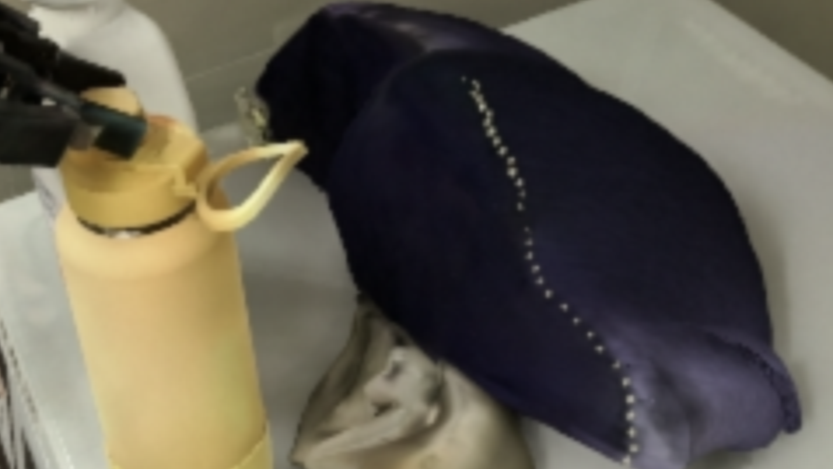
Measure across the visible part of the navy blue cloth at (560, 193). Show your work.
Physical size ≈ 19.9 cm
Edge pixels: (452, 367), (620, 98)
Apparent size = √((620 − 452)² + (367 − 98)²) = 317 px
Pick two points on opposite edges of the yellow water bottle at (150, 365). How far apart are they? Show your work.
Physical size ≈ 8.8 cm
Edge pixels: (88, 377), (251, 348)
Apparent size = √((251 − 88)² + (377 − 348)²) = 166 px
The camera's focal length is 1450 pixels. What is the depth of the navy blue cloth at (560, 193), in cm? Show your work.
Depth = focal length × physical size / apparent size = 1450 × 19.9 / 317 = 91.0 cm
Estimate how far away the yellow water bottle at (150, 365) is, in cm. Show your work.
Depth = focal length × physical size / apparent size = 1450 × 8.8 / 166 = 76.9 cm
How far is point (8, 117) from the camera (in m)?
0.622
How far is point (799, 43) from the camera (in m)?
1.367
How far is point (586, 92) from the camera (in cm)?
91.3
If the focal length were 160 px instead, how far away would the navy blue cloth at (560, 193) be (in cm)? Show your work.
Depth = focal length × physical size / apparent size = 160 × 19.9 / 317 = 10.0 cm
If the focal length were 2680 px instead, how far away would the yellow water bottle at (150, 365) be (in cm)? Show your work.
Depth = focal length × physical size / apparent size = 2680 × 8.8 / 166 = 142.1 cm
